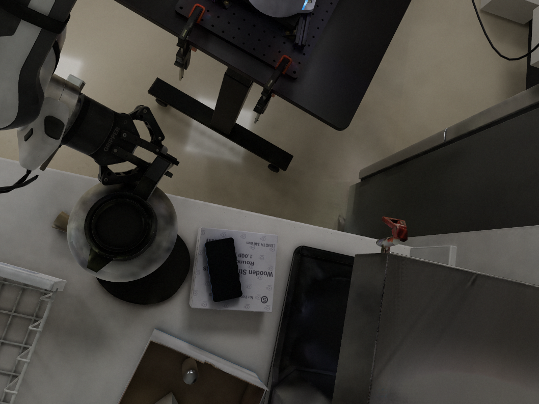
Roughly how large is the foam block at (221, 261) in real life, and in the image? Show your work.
True size ≈ 10.5 cm
Endpoints: (218, 239), (227, 299)
Size in pixels = sqrt((227 - 218)^2 + (299 - 239)^2) = 61 px
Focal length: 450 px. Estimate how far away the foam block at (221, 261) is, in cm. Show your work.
Distance = focal length * true size / size in pixels = 450 * 10.5 / 61 = 77.5 cm
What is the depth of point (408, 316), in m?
0.500
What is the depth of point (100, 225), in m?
0.627
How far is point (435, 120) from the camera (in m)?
2.100
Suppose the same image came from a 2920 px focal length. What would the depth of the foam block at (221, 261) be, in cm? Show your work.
Distance = focal length * true size / size in pixels = 2920 * 10.5 / 61 = 502.6 cm
